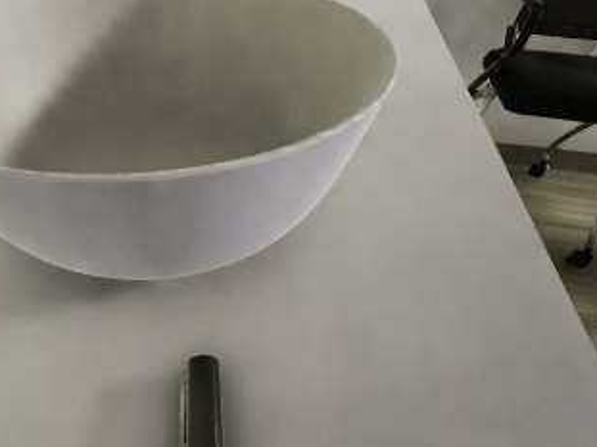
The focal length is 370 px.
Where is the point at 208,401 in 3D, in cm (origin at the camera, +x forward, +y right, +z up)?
(9.4, -2.8, -5.0)

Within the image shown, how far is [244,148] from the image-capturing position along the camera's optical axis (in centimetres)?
20.0

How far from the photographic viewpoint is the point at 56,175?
0.07 meters

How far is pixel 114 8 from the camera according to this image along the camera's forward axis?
0.613ft

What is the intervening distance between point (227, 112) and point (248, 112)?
13 millimetres

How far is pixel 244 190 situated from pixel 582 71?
1627mm

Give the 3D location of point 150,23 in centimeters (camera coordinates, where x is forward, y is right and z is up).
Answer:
(19.8, -8.7, 10.5)

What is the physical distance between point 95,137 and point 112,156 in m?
0.02

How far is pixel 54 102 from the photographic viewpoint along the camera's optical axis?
17.4 cm

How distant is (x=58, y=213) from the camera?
75mm

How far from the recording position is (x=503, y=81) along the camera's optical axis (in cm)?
136.5

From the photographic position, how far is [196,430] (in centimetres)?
8.8

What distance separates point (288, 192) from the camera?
10.3 centimetres

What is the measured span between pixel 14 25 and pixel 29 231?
0.13 meters
